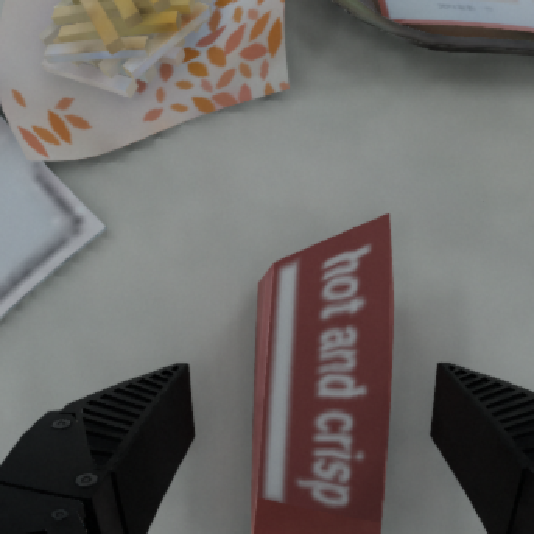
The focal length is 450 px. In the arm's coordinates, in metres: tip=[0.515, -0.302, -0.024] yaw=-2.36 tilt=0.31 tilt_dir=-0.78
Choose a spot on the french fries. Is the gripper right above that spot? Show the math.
French fries: at (114, 47)
Where the gripper would land: (311, 386)
Offset right in the picture: about -0.085 m
Offset up in the picture: about 0.138 m
Picture right, in the arm's axes = (cos(yaw), sin(yaw)) = (cos(-2.36), sin(-2.36)) = (-0.710, -0.704)
Picture up, in the arm's axes = (-sin(yaw), cos(yaw)) = (0.704, -0.710)
Move = offset right * picture right + offset up * picture up = -0.085 * (-0.710, -0.704) + 0.138 * (0.704, -0.710) = (0.158, -0.038) m
Goal = tip + move = (0.515, -0.302) + (0.158, -0.038) = (0.673, -0.340) m
Distance to move = sqrt(0.158^2 + (-0.038)^2) = 0.163 m
Lined up (within 0.02 m)? 0.163 >= 0.02, so no
